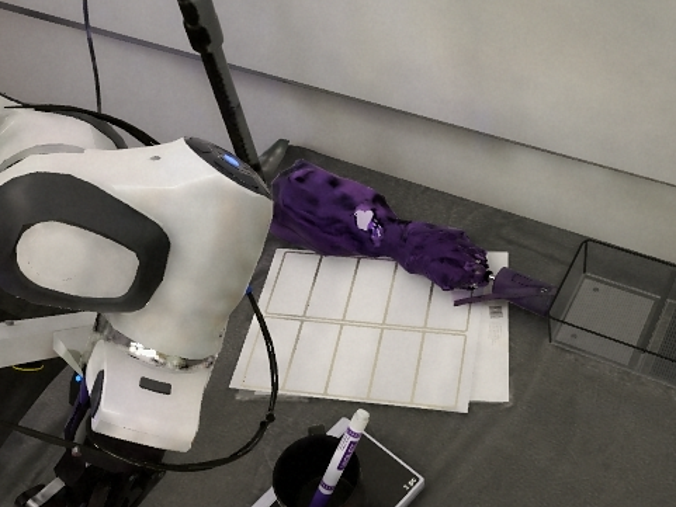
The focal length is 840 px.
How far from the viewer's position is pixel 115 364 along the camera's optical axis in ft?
1.817

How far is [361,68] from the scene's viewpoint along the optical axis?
3.499 ft

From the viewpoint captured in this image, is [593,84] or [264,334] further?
[593,84]

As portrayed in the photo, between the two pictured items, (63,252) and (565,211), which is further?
(565,211)

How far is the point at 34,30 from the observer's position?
1.412 metres

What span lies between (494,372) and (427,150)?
32.2 centimetres

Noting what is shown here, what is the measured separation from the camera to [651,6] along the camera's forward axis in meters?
0.798

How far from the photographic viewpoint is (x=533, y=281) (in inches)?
38.58

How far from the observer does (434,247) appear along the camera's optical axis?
1.017 meters

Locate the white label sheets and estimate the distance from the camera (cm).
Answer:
[432, 349], 98.5 cm

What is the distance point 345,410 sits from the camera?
3.125ft

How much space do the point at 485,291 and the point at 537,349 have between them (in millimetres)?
102

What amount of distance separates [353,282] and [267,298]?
0.361 ft

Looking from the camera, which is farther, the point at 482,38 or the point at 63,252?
the point at 482,38

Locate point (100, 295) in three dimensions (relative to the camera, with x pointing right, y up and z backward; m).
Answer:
(-0.145, -0.026, -0.523)

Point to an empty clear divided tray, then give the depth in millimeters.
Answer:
[623,337], 961 millimeters

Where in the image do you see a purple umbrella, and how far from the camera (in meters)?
[368,222], 1.070 meters

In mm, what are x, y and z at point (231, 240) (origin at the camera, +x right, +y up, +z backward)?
(-68, 8, -546)

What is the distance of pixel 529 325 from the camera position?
993 mm

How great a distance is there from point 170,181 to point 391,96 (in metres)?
0.591
